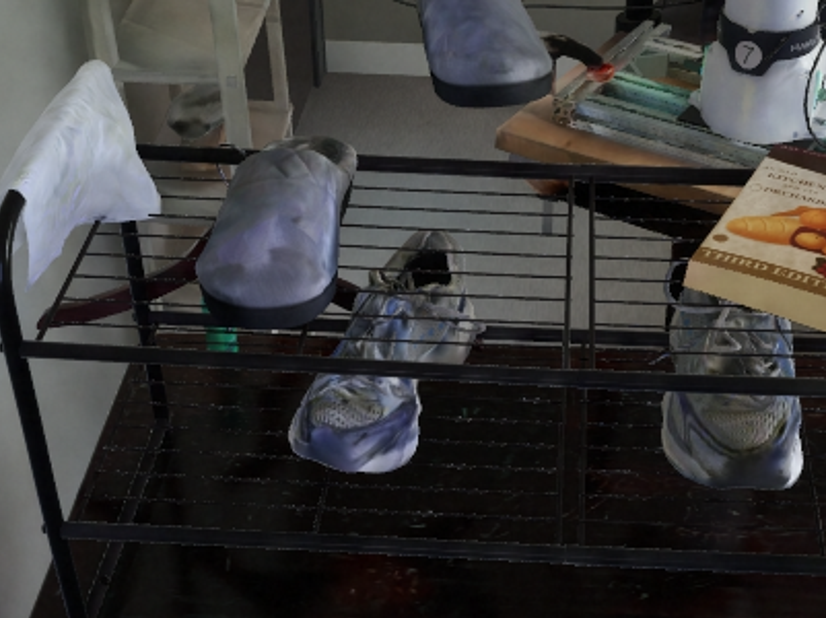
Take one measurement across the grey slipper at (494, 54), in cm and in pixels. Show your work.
Physical size ≈ 10.0 cm
Edges: (426, 54), (549, 54)
Apparent size = 549 − 426 = 123 px
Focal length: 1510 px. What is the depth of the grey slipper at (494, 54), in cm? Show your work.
Distance = focal length × physical size / apparent size = 1510 × 10.0 / 123 = 122.8 cm
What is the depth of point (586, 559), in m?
1.146
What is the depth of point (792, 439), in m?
1.184
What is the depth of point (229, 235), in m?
1.076
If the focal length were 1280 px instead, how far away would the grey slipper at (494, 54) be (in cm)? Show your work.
Distance = focal length × physical size / apparent size = 1280 × 10.0 / 123 = 104.1 cm
